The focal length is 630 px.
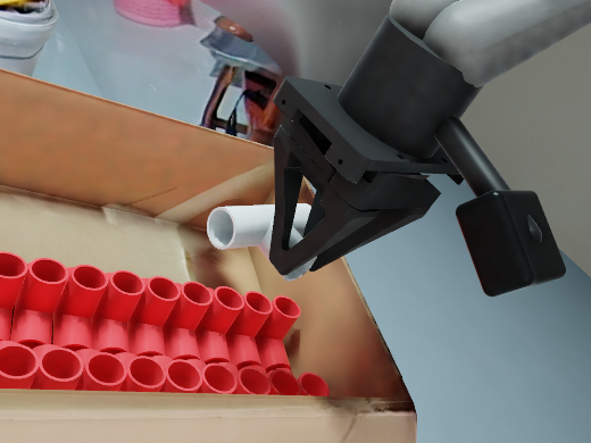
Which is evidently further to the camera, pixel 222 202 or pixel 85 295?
pixel 222 202

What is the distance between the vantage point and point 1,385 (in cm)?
31.5

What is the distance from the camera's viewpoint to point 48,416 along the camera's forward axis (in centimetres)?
24.8

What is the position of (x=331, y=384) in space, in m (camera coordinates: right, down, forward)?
(0.025, 0.113, 0.436)

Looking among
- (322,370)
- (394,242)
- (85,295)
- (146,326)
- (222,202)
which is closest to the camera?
(85,295)

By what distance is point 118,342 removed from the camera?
39.7 cm

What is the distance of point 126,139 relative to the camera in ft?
1.649

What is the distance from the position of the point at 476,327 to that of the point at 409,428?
5.831 feet

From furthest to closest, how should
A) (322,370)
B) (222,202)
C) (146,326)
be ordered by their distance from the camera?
(222,202)
(322,370)
(146,326)

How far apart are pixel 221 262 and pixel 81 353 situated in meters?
0.194

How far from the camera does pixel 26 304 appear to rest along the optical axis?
0.382 m

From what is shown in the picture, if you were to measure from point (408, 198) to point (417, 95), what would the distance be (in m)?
0.057

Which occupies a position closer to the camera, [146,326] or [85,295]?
[85,295]

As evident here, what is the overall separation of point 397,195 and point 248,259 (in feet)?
0.953

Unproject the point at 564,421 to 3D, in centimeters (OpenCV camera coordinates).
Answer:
(78.6, 58.7, 185.2)

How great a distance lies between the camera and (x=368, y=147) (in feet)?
0.924

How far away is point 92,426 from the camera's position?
0.834 ft

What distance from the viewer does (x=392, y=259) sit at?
6.978ft

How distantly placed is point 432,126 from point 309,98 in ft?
0.191

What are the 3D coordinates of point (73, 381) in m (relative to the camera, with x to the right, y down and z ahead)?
(-0.117, 0.084, 0.331)

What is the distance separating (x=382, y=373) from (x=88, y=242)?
25.0 centimetres

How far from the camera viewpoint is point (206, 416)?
28.5cm

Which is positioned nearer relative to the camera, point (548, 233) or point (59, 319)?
point (548, 233)
